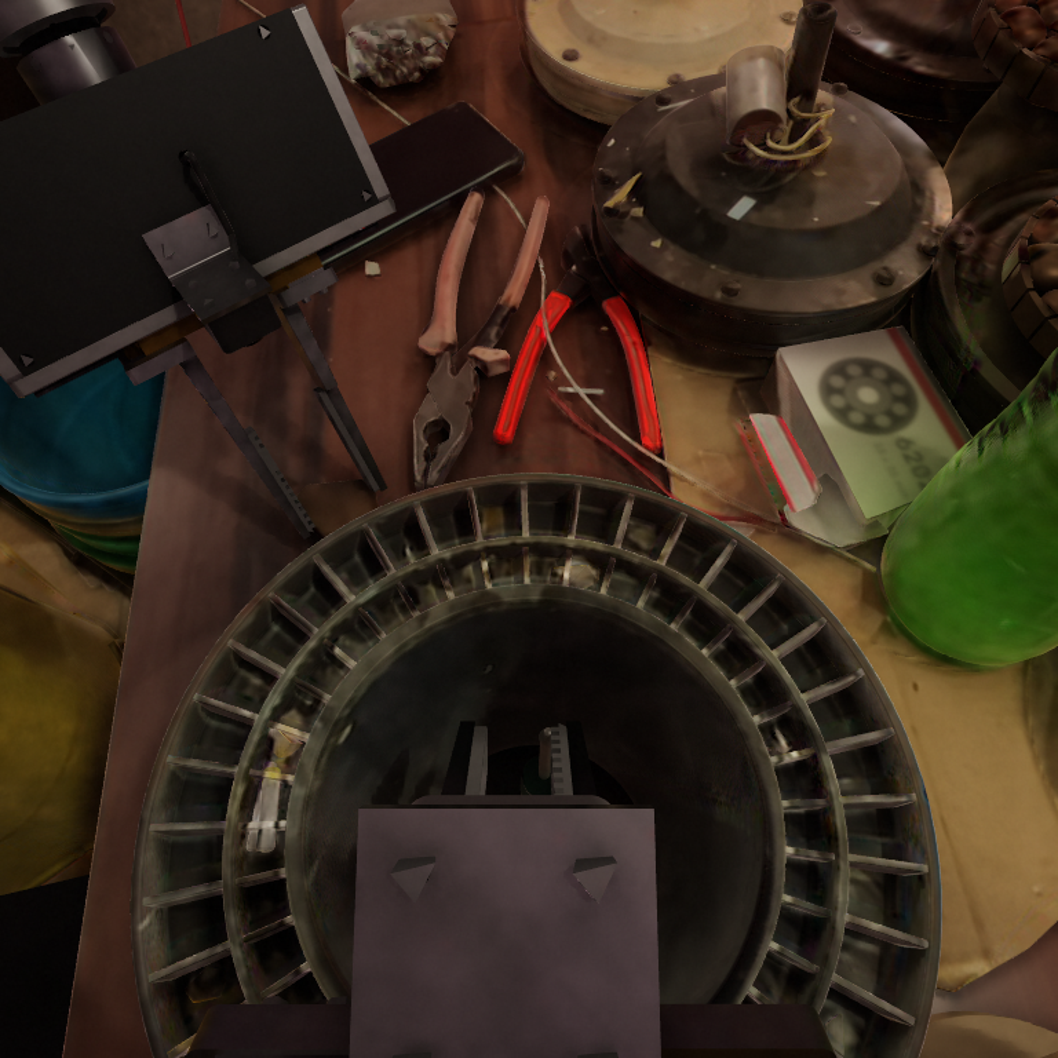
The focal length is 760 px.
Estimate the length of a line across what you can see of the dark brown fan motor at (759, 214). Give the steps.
Physical size ≈ 18.8 cm
Edge pixels: (621, 294), (909, 128)
Size in the image = √((909 - 621)² + (294 - 128)²) = 332 px
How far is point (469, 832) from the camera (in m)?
0.07
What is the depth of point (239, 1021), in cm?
8.9
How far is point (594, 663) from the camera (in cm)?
20.9
